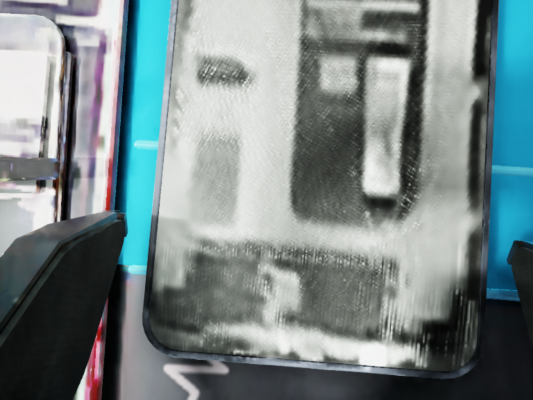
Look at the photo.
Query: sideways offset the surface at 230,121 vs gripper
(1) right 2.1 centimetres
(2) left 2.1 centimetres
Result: (2)
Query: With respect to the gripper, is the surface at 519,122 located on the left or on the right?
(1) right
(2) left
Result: (1)
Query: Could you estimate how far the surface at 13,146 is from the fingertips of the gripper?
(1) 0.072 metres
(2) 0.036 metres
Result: (1)
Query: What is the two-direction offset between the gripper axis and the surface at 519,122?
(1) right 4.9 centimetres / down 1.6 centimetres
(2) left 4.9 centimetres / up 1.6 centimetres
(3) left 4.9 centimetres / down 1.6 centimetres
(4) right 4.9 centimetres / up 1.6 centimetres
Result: (4)
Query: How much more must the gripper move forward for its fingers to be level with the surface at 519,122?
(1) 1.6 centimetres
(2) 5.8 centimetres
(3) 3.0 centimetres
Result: (3)
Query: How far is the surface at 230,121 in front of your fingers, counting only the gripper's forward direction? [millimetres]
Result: 14 millimetres
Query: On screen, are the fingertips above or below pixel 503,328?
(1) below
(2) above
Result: (2)
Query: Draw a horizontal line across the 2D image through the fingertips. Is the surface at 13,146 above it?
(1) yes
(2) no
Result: (1)
